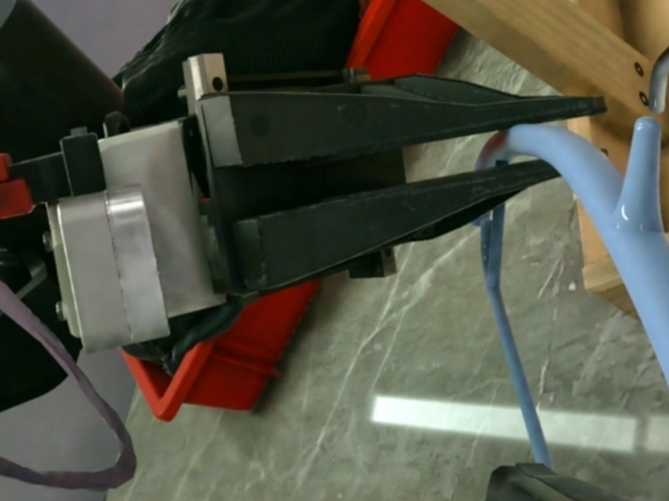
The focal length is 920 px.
the blue hanger at (668, 296) camera depth	15.7 cm
pixel (309, 376) observed depth	67.3 cm
lens-to-pixel (641, 377) distance	45.5 cm
pixel (309, 376) to pixel (39, 111) straight line	39.0 cm
